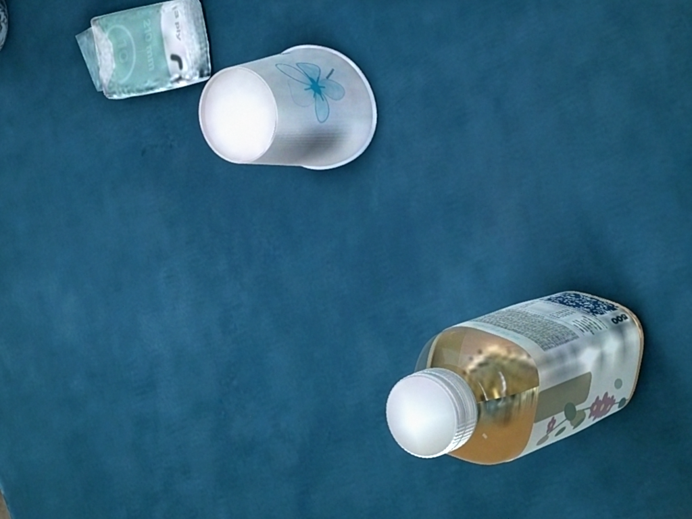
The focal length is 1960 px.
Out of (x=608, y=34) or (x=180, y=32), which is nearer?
(x=608, y=34)

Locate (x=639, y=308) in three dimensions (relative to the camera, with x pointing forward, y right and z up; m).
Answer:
(1.034, 0.155, -0.026)

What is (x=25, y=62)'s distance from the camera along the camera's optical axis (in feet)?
4.08

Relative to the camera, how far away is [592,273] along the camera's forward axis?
3.434 ft

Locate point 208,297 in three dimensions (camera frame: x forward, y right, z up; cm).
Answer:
(119.0, -8.3, -2.3)

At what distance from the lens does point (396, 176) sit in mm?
1105

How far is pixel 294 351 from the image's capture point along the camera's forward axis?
3.806 feet

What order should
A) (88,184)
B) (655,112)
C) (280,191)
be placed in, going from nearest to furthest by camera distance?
(655,112) < (280,191) < (88,184)

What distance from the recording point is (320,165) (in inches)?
44.22

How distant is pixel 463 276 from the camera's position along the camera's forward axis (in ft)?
3.58

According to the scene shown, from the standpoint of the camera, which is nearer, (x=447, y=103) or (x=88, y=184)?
(x=447, y=103)

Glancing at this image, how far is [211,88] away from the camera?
1.07m

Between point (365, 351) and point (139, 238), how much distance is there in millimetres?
174

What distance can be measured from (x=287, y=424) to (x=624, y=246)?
0.819 feet

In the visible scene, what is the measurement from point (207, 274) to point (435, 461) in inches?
7.31

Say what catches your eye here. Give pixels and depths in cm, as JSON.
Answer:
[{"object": "drink bottle", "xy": [532, 385], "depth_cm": 92.6}]

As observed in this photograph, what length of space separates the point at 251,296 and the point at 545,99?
0.758 ft

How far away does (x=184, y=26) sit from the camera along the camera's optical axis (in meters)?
1.15
